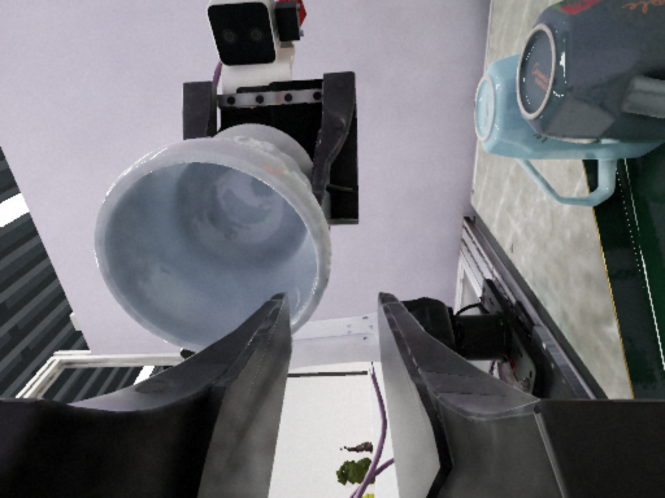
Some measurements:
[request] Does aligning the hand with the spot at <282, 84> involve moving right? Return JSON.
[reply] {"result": false}
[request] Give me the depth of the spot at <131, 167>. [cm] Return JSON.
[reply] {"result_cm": 14}
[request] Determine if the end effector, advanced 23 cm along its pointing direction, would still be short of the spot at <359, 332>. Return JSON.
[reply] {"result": false}
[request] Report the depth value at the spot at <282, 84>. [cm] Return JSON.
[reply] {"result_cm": 28}
